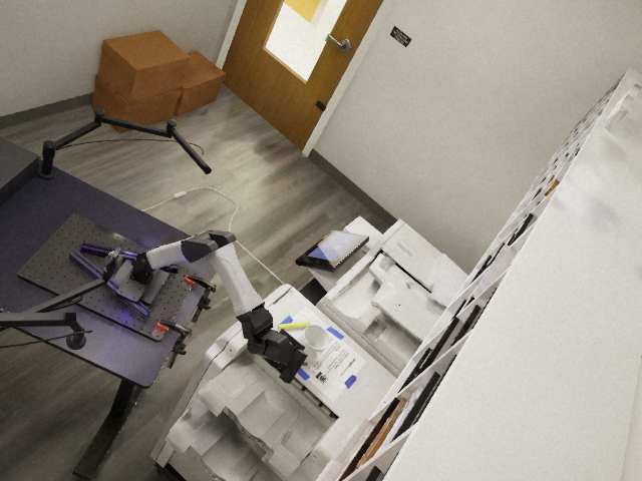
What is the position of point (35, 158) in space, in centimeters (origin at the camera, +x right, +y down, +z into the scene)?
(-94.0, -26.9, 181.5)

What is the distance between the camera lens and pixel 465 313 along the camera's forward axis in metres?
1.246

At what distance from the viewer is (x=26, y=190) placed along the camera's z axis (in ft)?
5.983

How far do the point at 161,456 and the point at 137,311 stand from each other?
0.796 metres

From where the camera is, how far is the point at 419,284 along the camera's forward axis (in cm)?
208.6

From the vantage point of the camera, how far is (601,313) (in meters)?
1.150

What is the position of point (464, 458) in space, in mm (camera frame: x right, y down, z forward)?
(199, 301, 761)

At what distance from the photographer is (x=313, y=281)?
224.5 centimetres

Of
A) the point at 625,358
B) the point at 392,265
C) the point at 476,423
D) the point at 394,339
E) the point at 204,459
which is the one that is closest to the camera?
the point at 476,423

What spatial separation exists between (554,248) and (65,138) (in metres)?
1.576

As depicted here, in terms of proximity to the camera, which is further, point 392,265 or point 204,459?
point 392,265

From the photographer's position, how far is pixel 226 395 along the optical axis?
61.65 inches

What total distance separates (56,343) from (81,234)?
0.397 metres

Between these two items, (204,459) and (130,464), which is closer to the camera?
(204,459)

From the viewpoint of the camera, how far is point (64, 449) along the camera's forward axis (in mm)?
2211

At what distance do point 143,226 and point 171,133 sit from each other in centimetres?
37.9

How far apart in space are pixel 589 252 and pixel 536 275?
254 mm

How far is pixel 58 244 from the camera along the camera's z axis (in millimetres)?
1729

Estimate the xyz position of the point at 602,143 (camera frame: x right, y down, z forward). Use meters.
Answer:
(0.935, -0.322, 1.831)

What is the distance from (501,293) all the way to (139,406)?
1924 mm

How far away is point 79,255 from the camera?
170.4 cm

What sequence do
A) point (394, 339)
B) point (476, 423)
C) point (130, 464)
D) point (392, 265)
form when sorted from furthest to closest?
point (130, 464) > point (392, 265) > point (394, 339) > point (476, 423)

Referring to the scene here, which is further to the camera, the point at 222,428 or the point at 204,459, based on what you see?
the point at 222,428
